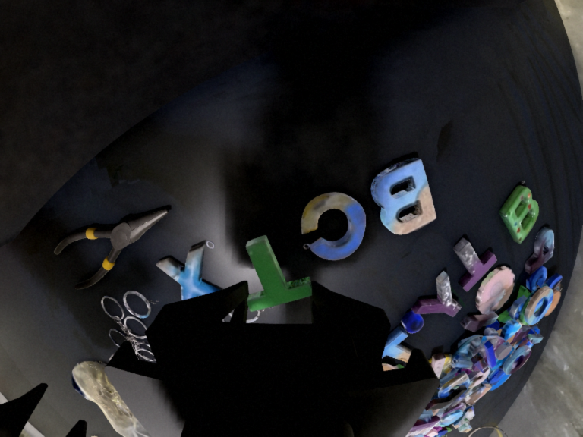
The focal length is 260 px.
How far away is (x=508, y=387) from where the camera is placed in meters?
0.268

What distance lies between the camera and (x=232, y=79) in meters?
0.143

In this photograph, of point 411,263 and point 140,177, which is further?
point 411,263

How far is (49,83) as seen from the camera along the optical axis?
4.2 centimetres

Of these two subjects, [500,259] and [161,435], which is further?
[500,259]

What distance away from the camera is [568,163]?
15.4 cm

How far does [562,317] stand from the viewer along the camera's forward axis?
0.694 ft

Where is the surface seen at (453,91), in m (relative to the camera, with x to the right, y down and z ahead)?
(0.117, -0.092, 0.143)

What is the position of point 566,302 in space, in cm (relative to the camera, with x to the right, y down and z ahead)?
(41.4, 12.6, 20.5)

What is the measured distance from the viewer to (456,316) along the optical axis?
0.660 ft

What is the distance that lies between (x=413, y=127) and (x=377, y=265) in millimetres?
102

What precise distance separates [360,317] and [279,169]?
4.23 inches

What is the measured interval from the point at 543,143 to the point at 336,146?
0.702 ft

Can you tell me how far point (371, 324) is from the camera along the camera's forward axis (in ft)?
0.266

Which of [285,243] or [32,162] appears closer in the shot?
[32,162]

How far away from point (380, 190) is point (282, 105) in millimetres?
81

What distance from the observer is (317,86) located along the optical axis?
145 mm
